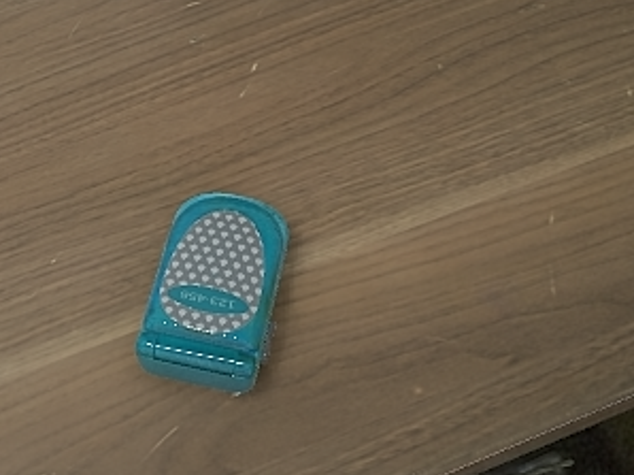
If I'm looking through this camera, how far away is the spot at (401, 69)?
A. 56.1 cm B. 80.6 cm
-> A. 56.1 cm
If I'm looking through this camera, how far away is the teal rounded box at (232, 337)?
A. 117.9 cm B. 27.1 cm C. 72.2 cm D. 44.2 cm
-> D. 44.2 cm
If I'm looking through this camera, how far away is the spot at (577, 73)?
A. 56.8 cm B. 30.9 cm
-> A. 56.8 cm
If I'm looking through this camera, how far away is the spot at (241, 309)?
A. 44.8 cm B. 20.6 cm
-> A. 44.8 cm
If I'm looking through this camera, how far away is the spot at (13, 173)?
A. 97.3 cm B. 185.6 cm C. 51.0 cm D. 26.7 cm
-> C. 51.0 cm
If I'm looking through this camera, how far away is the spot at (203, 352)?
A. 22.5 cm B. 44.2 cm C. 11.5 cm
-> B. 44.2 cm
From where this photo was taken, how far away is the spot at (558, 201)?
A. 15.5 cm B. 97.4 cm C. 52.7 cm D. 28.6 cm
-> C. 52.7 cm
